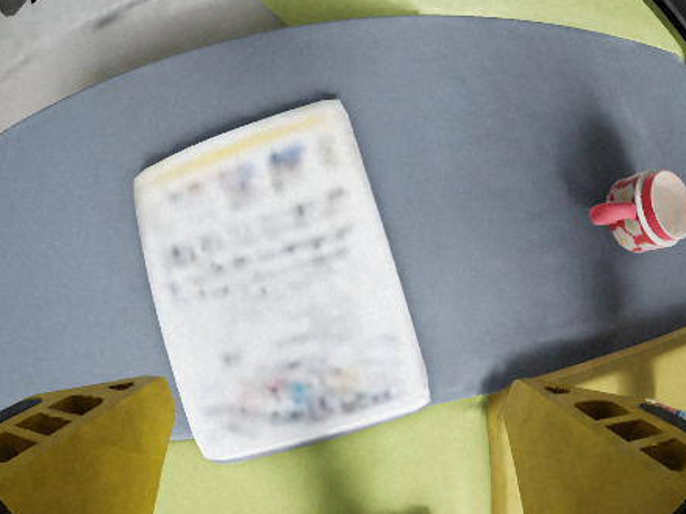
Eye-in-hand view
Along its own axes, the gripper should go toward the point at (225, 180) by 122 millimeters left and 4 millimeters up.
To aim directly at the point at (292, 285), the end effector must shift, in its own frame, down.
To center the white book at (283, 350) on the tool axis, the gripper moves 59 millimeters left and 148 millimeters down.
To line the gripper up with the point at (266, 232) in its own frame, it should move 77 millimeters left and 45 millimeters down.
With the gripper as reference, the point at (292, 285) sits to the left.
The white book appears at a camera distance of 361 millimeters.
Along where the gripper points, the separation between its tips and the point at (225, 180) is 303 millimeters.
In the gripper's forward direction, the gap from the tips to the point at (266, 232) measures 278 millimeters.
